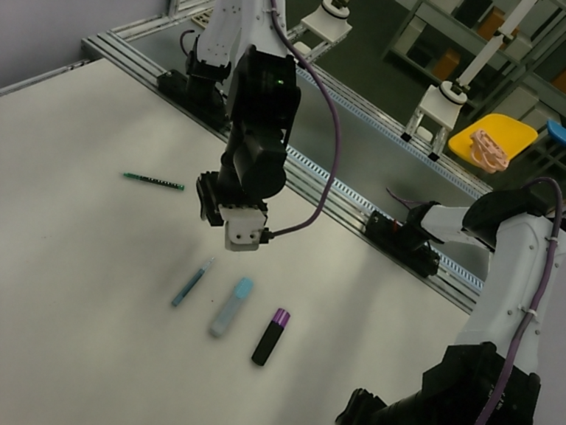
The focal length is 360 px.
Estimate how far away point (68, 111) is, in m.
0.74
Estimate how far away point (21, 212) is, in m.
0.58
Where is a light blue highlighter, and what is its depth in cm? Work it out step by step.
Location: (225, 319)
Opposite edges: (214, 334), (237, 298)
Apparent size = √((237 − 214)² + (334 − 298)²) = 43 px
Physical size ≈ 7.2 cm
Depth = focal length × physical size ÷ apparent size = 360 × 7.2 ÷ 43 = 60.3 cm
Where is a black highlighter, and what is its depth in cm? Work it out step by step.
Location: (259, 356)
Opposite edges: (256, 363), (278, 323)
Apparent size = √((278 − 256)² + (363 − 323)²) = 46 px
Physical size ≈ 7.6 cm
Depth = focal length × physical size ÷ apparent size = 360 × 7.6 ÷ 46 = 59.5 cm
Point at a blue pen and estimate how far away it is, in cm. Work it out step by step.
Location: (175, 302)
Opposite edges: (173, 305), (203, 269)
Apparent size = √((203 − 173)² + (305 − 269)²) = 47 px
Physical size ≈ 8.1 cm
Depth = focal length × physical size ÷ apparent size = 360 × 8.1 ÷ 47 = 62.0 cm
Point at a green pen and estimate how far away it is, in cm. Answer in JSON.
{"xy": [181, 187], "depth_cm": 72.8}
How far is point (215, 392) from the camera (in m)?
0.55
